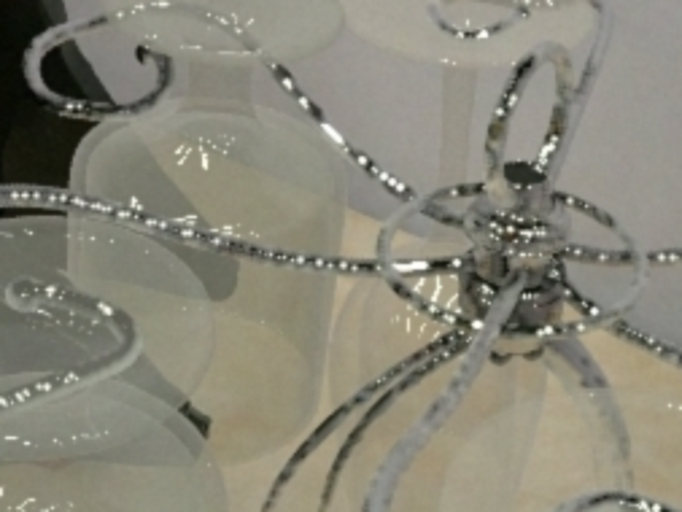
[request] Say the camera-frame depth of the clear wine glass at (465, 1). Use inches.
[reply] about 14.7 inches
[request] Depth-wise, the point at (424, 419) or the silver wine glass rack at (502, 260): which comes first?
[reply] the point at (424, 419)
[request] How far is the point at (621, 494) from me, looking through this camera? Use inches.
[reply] about 8.1 inches
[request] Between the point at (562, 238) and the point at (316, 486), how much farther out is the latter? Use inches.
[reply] about 16.3 inches
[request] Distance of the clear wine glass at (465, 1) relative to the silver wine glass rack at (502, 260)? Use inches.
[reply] about 4.7 inches
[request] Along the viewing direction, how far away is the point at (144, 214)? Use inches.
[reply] about 10.6 inches
